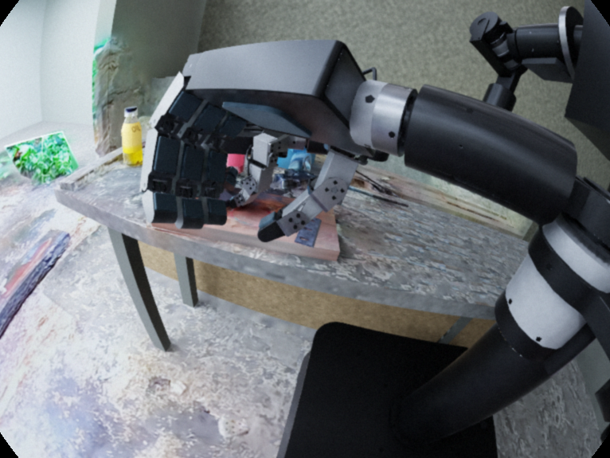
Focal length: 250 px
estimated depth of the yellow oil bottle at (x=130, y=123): 499 mm
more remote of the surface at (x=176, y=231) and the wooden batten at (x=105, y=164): The wooden batten at (x=105, y=164)
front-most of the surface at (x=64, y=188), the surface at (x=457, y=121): The surface at (x=457, y=121)
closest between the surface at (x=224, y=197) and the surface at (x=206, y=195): The surface at (x=206, y=195)
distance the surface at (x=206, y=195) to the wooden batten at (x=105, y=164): 534 mm
